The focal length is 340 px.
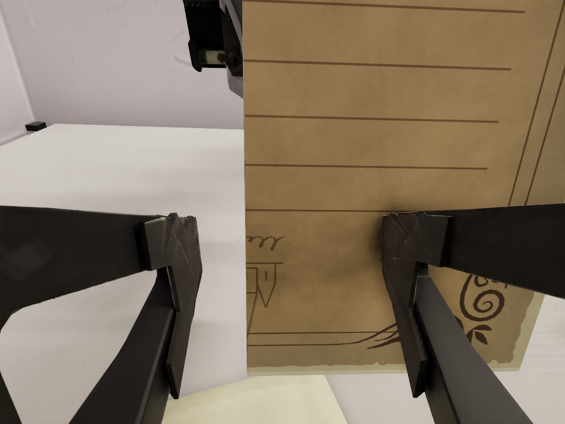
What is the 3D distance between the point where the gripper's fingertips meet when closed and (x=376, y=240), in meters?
0.02

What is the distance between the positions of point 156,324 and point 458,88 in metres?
0.09

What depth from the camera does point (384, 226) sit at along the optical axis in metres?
0.09

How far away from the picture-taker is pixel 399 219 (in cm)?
7.9

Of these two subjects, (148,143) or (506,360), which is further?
(148,143)

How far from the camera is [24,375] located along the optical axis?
0.18 meters

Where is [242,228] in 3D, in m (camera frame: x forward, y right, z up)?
(0.318, -0.038, -0.015)

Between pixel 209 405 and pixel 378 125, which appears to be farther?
pixel 209 405

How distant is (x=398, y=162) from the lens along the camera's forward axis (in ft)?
0.28

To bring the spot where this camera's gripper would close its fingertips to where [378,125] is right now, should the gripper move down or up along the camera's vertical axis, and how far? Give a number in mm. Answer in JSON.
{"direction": "up", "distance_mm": 29}

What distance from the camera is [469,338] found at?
10.6 cm

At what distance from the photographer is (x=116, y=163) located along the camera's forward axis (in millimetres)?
455

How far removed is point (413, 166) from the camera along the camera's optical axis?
3.39 inches

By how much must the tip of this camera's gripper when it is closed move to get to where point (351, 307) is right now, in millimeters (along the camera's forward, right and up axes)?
(9, 18, -21)

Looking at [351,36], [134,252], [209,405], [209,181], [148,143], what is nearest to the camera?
[134,252]

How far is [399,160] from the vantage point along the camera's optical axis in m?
0.09

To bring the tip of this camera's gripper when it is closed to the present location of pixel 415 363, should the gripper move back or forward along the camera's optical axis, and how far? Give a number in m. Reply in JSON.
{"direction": "back", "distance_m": 0.025}

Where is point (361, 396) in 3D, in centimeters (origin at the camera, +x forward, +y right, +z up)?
(17.6, 4.2, -9.7)

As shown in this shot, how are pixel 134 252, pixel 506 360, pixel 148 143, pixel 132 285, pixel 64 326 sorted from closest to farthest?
1. pixel 134 252
2. pixel 506 360
3. pixel 64 326
4. pixel 132 285
5. pixel 148 143

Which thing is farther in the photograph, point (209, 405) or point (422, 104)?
point (209, 405)

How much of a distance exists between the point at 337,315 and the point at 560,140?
2.96 inches

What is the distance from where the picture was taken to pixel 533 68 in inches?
3.12

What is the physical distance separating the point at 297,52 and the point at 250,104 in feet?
0.05

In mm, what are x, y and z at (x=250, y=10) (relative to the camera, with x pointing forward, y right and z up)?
(72, -7, 43)

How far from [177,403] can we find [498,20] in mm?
193

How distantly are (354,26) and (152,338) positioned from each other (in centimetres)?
7.9

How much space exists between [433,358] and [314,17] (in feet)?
0.24
